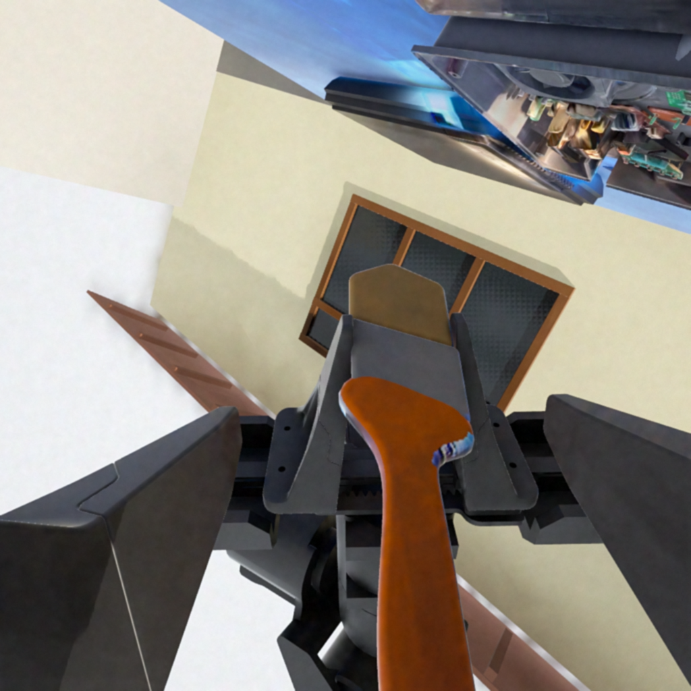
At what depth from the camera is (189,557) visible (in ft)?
0.264

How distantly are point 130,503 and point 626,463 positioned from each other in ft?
0.269

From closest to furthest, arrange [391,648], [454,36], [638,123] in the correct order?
[391,648] < [454,36] < [638,123]

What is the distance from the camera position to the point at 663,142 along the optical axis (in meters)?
0.402

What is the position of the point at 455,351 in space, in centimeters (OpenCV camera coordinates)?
(3.8, 0.2, 15.6)

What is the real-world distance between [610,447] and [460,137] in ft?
1.781

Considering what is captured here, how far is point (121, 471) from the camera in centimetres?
7.2

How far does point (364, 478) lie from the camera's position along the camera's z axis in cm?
20.3

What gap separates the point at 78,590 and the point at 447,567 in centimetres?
8.7

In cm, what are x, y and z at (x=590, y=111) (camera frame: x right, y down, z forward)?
(21.9, -20.9, 40.2)

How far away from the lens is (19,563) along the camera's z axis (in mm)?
45

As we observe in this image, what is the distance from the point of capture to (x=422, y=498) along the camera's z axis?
12.4 centimetres

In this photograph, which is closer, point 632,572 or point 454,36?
point 632,572

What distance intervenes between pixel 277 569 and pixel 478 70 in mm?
411

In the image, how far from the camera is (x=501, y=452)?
0.637 ft

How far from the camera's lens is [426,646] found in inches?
4.06

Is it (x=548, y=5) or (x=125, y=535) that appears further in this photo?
(x=548, y=5)
